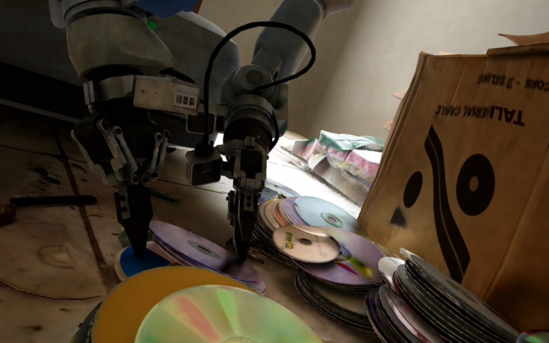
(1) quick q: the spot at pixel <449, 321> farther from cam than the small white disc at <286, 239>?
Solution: no
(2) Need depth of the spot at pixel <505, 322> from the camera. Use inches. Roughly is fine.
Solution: Looks like 17 inches.
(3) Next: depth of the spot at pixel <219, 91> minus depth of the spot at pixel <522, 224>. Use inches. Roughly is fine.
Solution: 11 inches, approximately.
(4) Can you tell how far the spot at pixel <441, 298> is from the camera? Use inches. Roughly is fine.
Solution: The depth is 15 inches.
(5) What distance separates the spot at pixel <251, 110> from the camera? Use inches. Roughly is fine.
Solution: About 24 inches.
